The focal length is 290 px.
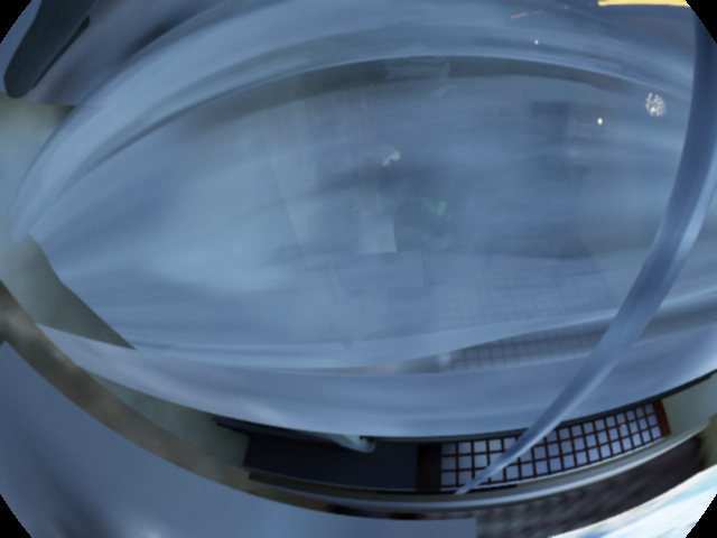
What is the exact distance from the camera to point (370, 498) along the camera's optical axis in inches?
43.67

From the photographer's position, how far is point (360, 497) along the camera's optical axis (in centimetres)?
112.1

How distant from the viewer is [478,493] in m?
1.011

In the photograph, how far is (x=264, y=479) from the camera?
1.240 meters

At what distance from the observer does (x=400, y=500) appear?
3.529 ft

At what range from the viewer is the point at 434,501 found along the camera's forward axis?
103.7cm

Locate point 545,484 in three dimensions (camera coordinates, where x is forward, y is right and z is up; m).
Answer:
(0.934, 0.906, -1.047)

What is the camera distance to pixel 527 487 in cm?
95.9

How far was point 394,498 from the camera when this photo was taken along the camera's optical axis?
109.0 centimetres

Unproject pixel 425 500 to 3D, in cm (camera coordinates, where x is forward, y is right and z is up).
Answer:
(105.2, 31.5, -109.5)

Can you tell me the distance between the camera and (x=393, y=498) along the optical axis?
109.1cm

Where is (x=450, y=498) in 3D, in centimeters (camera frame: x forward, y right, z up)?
(103.1, 43.6, -108.2)
